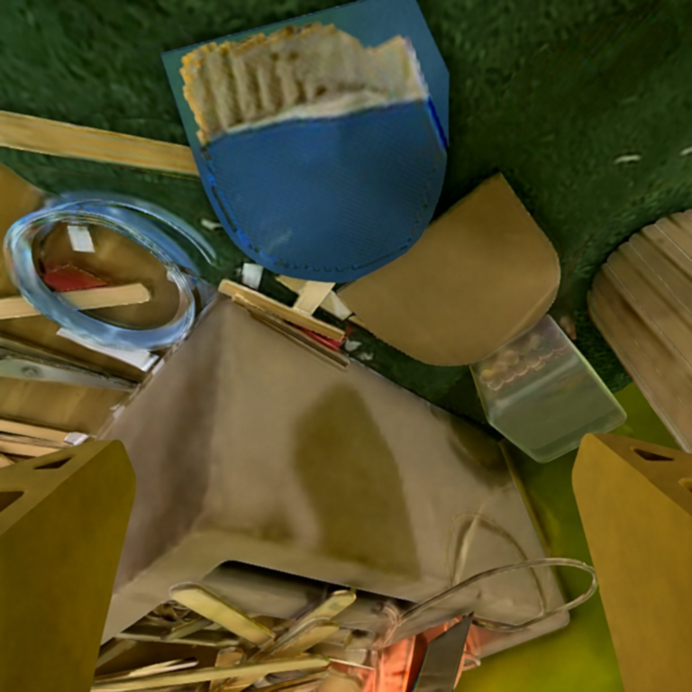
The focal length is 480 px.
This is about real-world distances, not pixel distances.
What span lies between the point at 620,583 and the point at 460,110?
0.13 m

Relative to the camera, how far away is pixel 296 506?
0.467 feet

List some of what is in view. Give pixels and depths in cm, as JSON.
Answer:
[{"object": "craft stick", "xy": [22, 126], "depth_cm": 13.5}, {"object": "short stick", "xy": [266, 305], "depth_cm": 18.2}]

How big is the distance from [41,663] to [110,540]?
2.3cm

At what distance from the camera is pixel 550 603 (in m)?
0.21

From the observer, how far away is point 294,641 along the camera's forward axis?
0.17 m

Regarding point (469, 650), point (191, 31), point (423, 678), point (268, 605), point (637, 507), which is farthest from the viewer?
point (469, 650)

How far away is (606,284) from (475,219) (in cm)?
6.2

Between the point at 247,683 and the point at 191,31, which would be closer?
the point at 191,31

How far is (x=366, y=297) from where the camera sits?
188mm

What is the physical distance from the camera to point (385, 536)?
0.532 feet

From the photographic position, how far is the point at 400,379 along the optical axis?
229 mm

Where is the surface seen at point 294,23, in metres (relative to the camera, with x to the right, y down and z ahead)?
(-0.013, -0.083, 0.125)

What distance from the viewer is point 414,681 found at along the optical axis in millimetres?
207

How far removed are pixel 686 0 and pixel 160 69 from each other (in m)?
0.15

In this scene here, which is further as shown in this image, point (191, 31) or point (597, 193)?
point (597, 193)

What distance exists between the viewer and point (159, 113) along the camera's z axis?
13.9cm

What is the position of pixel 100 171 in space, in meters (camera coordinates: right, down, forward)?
(-0.075, -0.053, 0.148)
